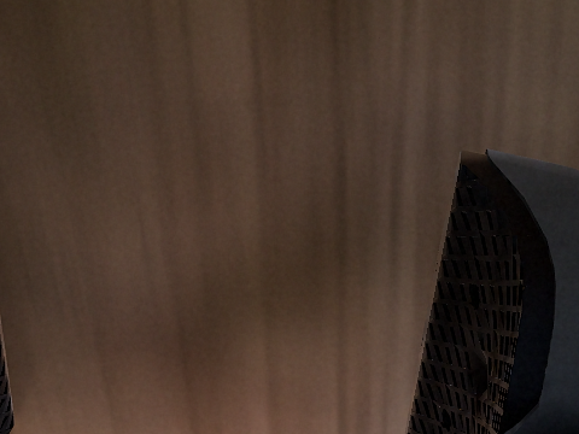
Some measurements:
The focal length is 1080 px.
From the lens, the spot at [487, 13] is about 23.6 centimetres away.
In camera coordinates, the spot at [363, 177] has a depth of 26.0 centimetres.
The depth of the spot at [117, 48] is 23.6 centimetres.
